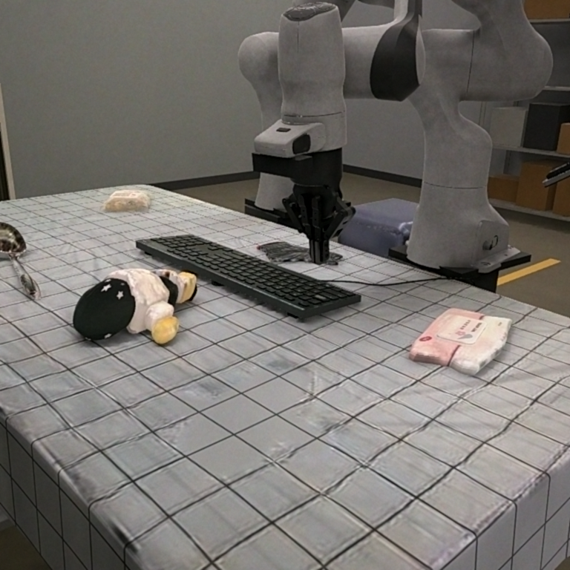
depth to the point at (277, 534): 48.1 centimetres.
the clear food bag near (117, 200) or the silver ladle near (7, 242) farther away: The clear food bag.
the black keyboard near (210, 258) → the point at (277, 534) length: 63.0 centimetres.
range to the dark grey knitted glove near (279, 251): 113.7 centimetres.
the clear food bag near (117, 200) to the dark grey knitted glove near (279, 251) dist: 49.6 centimetres.
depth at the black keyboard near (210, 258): 105.1 centimetres.
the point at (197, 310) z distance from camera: 89.3 centimetres.
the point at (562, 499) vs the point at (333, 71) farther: The point at (333, 71).
